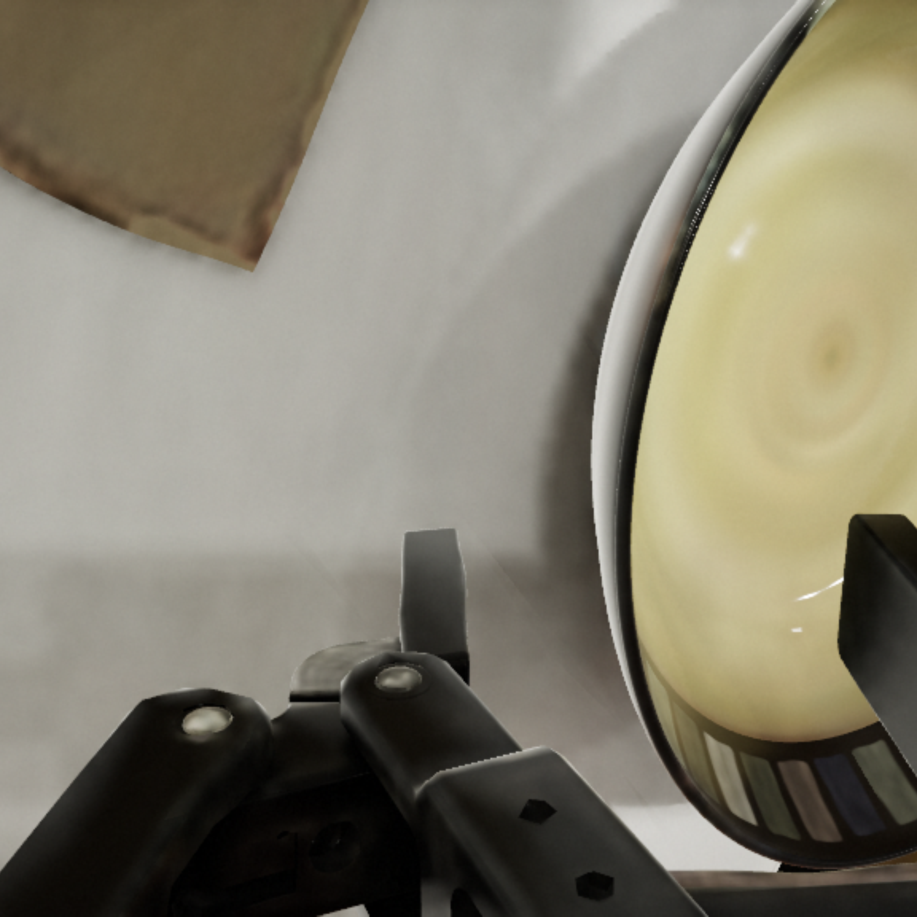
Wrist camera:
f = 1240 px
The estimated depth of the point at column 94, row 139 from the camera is 7.6 inches.
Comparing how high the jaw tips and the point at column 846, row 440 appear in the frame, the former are lower.
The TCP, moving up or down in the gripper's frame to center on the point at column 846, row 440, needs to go 0.9 inches down.
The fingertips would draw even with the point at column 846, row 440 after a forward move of 4.7 inches.
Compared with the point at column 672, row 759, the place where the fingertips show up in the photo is higher.
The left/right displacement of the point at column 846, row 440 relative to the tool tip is 2.8 inches right.
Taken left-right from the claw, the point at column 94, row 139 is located 3.2 inches left.
